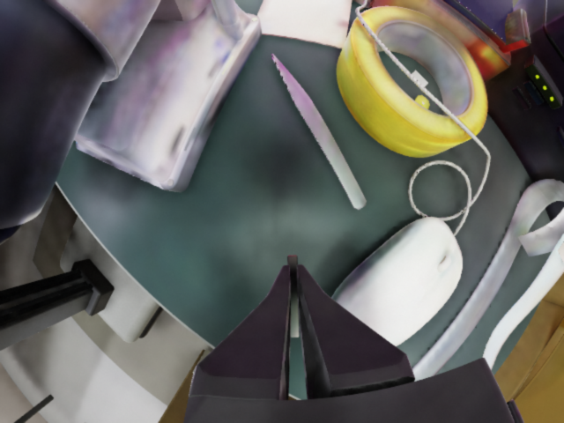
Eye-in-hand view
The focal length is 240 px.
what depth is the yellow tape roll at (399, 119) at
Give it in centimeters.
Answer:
Approx. 11.9 cm
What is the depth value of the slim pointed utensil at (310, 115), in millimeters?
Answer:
Approx. 154 mm
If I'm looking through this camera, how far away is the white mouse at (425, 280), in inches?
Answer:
Approx. 5.1 in
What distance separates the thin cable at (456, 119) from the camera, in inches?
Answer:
Approx. 4.3 in
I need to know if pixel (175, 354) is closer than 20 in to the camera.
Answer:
Nope
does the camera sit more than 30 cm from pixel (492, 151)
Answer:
Nope
